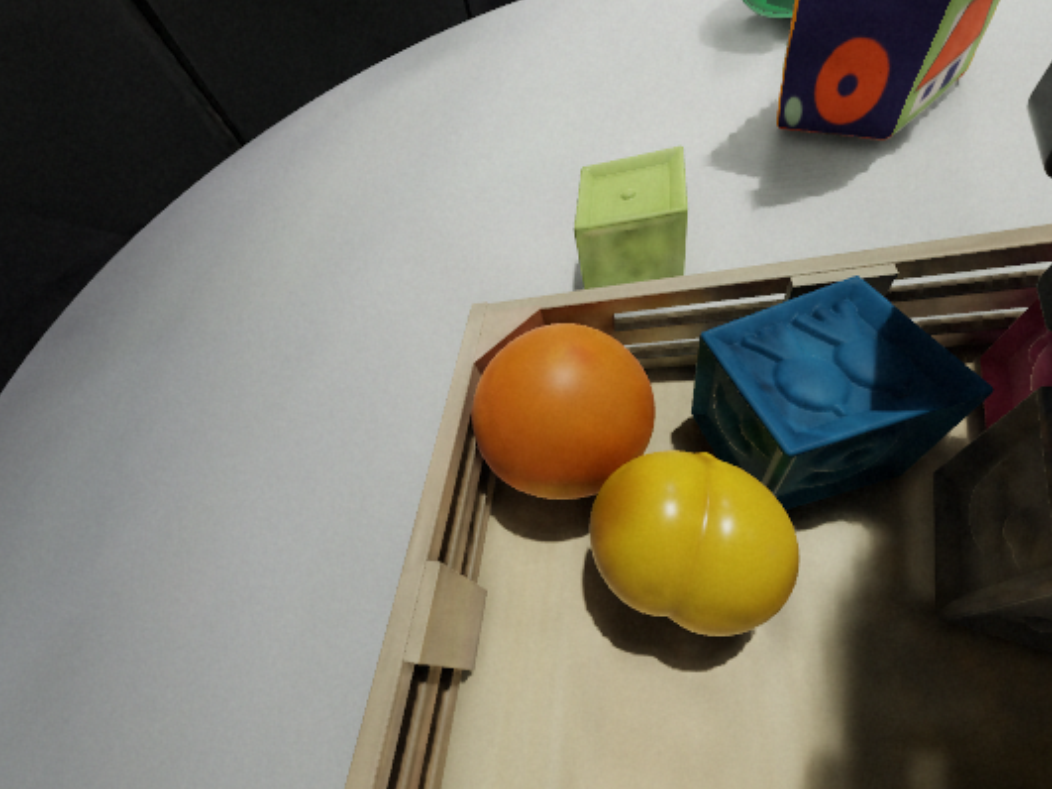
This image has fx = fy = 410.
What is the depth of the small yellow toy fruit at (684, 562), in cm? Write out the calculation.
True span ≈ 5.0 cm
Edge pixels: (660, 616), (730, 465)
Span in the image = √((730 − 660)² + (616 − 465)²) = 166 px
Depth = focal length × true span / span in the image = 410 × 5.0 / 166 = 12.3 cm
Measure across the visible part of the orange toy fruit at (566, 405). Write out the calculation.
True span ≈ 6.8 cm
Edge pixels: (491, 468), (631, 352)
Span in the image = √((631 − 491)² + (468 − 352)²) = 182 px
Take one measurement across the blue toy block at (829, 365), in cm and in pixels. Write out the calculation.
True span ≈ 7.4 cm
Edge pixels: (803, 295), (873, 483)
Span in the image = √((873 − 803)² + (483 − 295)²) = 201 px
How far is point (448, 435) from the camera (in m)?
0.165
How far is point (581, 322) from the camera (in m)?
0.190
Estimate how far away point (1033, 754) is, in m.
0.111
